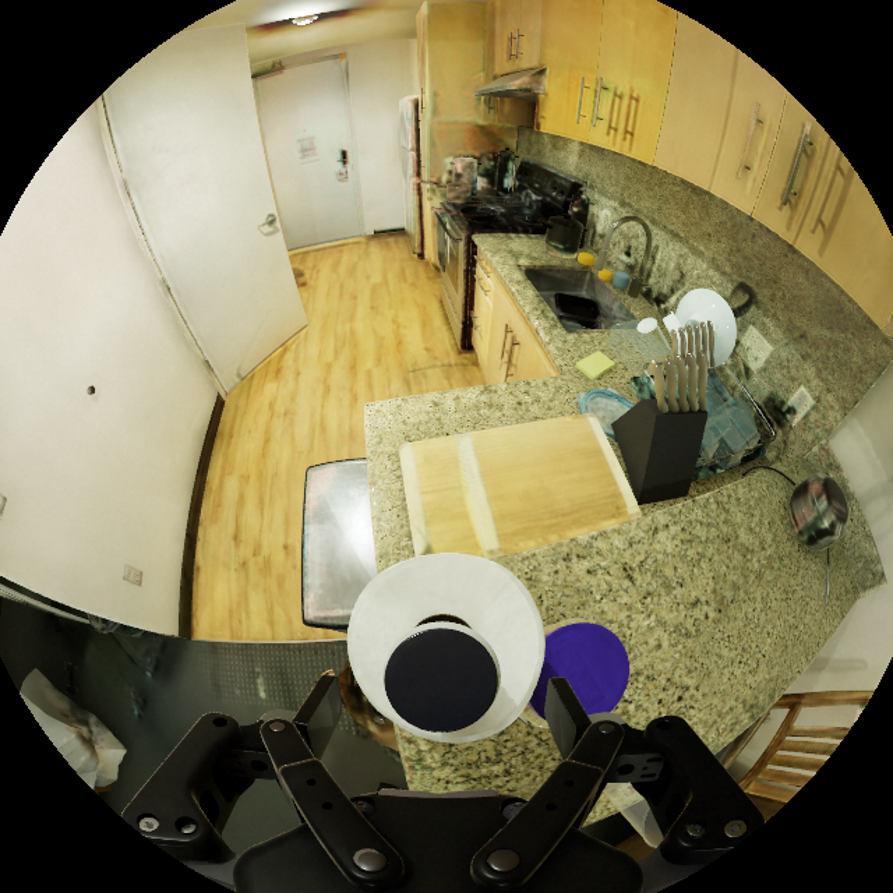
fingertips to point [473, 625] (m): 0.084
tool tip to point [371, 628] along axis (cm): 8.0
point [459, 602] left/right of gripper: right
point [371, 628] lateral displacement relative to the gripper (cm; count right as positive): -4.9
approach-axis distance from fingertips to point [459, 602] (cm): 9.0
